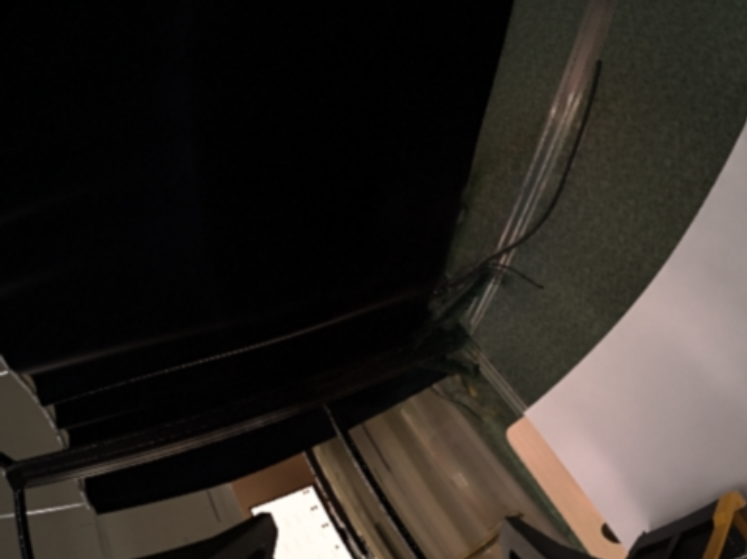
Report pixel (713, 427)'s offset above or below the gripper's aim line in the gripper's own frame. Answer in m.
0.042 metres down
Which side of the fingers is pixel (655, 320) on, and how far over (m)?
0.255 metres to the right
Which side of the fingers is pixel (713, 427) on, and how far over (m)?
0.316 metres to the right
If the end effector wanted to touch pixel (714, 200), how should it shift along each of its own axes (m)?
0.270 metres to the right; 0.169 metres up; 0.089 metres forward
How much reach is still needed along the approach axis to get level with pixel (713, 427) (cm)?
Approximately 9.6 centimetres
